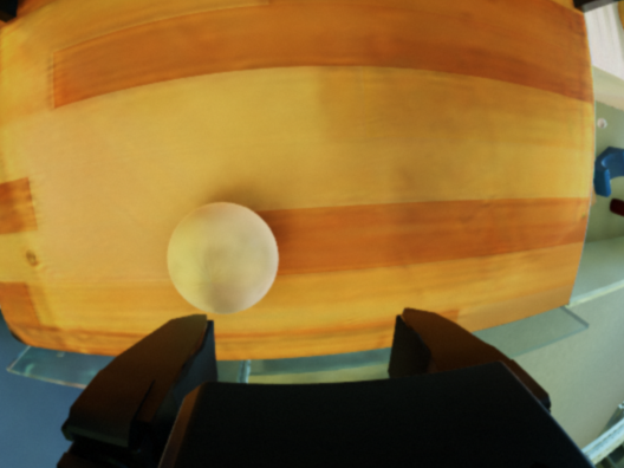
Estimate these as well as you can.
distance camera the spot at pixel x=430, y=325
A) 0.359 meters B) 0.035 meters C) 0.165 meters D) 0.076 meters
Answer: D
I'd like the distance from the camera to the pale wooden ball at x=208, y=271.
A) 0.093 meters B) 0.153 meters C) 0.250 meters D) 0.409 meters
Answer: A
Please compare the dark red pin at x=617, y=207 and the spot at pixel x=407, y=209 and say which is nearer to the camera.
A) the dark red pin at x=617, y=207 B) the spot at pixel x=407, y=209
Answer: B
